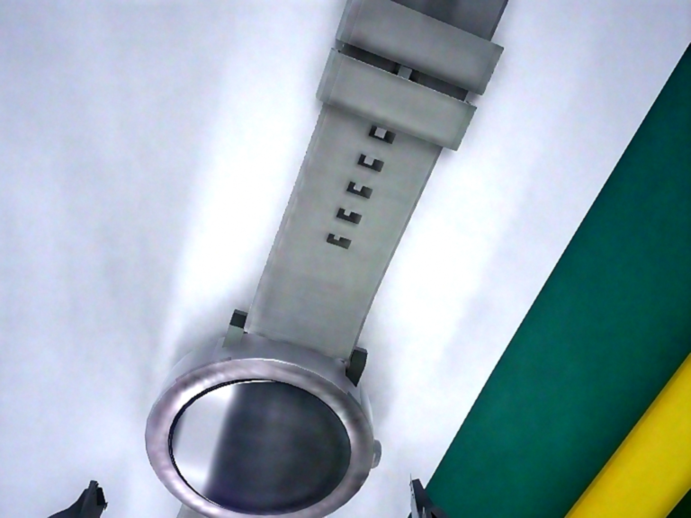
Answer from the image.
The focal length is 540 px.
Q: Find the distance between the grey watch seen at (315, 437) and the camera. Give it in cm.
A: The grey watch seen at (315, 437) appears at a camera distance of 10.8 cm.
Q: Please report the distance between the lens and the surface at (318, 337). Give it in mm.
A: Relative to the camera, the surface at (318, 337) sits at a depth of 106 mm.
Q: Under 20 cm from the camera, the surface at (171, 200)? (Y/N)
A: Y
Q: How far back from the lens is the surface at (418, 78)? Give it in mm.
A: The surface at (418, 78) is at a depth of 90 mm.
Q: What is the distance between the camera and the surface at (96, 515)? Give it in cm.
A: The depth of the surface at (96, 515) is 10.7 cm.
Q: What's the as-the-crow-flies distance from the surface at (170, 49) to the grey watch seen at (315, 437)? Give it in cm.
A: In the real scene, the surface at (170, 49) and the grey watch seen at (315, 437) are separated by 7.6 cm, point to point.
